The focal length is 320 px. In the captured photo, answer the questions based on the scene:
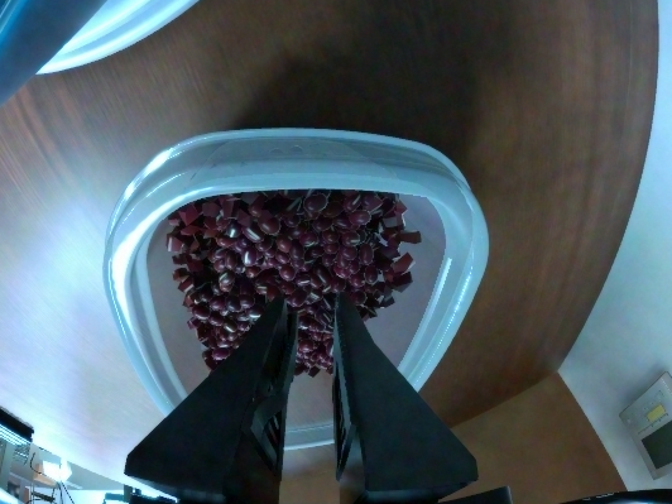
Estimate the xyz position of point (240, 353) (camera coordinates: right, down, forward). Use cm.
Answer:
(-2.4, 2.6, 7.7)

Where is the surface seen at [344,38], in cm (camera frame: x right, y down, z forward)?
(0.4, -8.7, 11.1)

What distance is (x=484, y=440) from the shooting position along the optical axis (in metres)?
0.427

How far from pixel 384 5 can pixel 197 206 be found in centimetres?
10.9

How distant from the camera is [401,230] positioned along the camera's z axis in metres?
0.121

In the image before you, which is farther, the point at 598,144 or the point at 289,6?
the point at 598,144

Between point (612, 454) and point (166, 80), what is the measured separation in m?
0.673

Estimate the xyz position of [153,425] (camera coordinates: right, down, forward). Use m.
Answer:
(-0.182, 0.173, 0.254)

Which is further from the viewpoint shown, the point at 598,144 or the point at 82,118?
the point at 598,144

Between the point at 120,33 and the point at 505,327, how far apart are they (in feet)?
1.157

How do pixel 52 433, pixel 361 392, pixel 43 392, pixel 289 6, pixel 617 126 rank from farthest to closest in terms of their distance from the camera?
1. pixel 52 433
2. pixel 43 392
3. pixel 617 126
4. pixel 289 6
5. pixel 361 392

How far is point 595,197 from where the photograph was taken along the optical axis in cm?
20.7

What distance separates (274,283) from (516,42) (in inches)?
6.65

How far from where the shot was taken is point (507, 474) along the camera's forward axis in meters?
0.369

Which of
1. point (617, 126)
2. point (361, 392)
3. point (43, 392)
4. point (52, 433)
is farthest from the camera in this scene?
point (52, 433)

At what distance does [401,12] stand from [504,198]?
0.418ft

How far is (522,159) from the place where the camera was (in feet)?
0.551

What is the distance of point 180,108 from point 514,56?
16.2 cm

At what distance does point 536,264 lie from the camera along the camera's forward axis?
23.6 cm

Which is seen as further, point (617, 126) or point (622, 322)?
point (622, 322)

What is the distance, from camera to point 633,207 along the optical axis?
0.767 feet

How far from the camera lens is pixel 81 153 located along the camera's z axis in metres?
0.107

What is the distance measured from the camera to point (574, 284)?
0.280m
